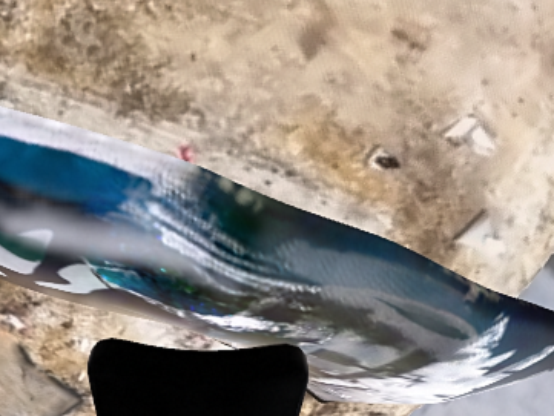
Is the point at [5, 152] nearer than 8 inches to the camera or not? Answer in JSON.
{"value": true}
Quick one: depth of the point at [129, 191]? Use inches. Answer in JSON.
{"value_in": 5}
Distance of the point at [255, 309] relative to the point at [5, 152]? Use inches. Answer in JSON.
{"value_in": 3}
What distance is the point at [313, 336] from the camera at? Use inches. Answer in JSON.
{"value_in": 6}
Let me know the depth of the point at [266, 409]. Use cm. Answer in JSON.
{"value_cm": 9}
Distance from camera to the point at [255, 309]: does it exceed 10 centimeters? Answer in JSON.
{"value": true}
